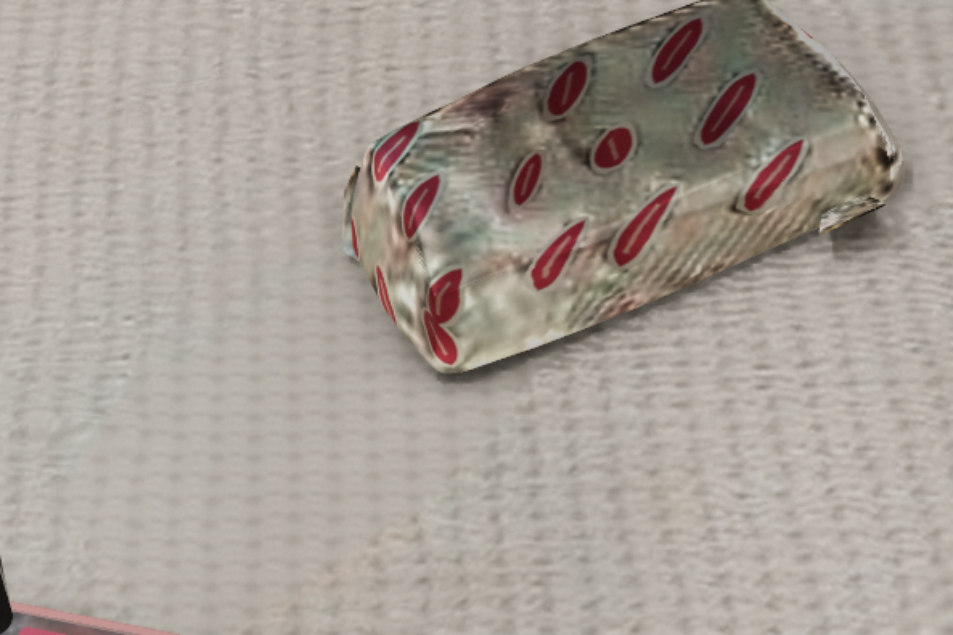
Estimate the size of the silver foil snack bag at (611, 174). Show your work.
Physical size ≈ 15.8 cm
Opposite edges: (365, 273), (853, 78)
Apparent size = √((853 - 365)² + (273 - 78)²) = 526 px
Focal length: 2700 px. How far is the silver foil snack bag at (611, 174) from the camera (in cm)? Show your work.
Depth = focal length · physical size / apparent size = 2700 · 15.8 / 526 = 81.1 cm
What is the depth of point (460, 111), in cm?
81.5
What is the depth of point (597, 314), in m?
0.79
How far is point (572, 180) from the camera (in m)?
0.79
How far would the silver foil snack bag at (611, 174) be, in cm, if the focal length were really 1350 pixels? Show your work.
Depth = focal length · physical size / apparent size = 1350 · 15.8 / 526 = 40.6 cm
